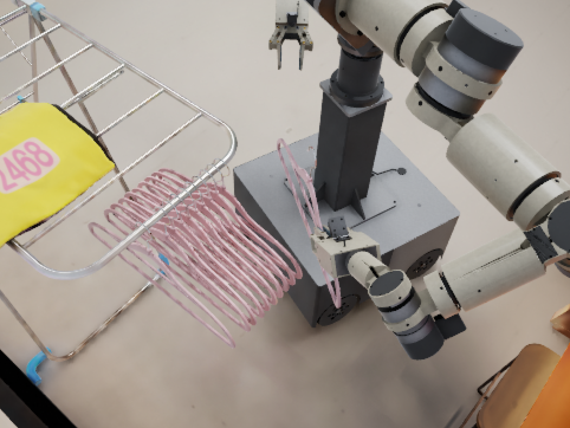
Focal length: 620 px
Order the pink hanger at (309, 182) and the point at (286, 1) by distance to the camera: which is closest?
[a] the pink hanger at (309, 182)
[b] the point at (286, 1)

[a] the pink hanger at (309, 182)

Camera distance of the metal drying rack at (27, 4)?
[a] 0.37 m
[b] 0.74 m
[c] 2.91 m
[d] 1.47 m

[d] 1.47 m

distance from the point at (286, 1) to the pink hanger at (309, 182)?
[a] 0.34 m
[b] 0.19 m
[c] 0.61 m

[c] 0.61 m

What distance separates the point at (383, 37) from the camera?
[a] 1.01 m
[b] 0.67 m

[a] 1.01 m

Which one is more distant from the lens: the point at (130, 187) or the point at (520, 365)?
[a] the point at (520, 365)
[b] the point at (130, 187)

[b] the point at (130, 187)

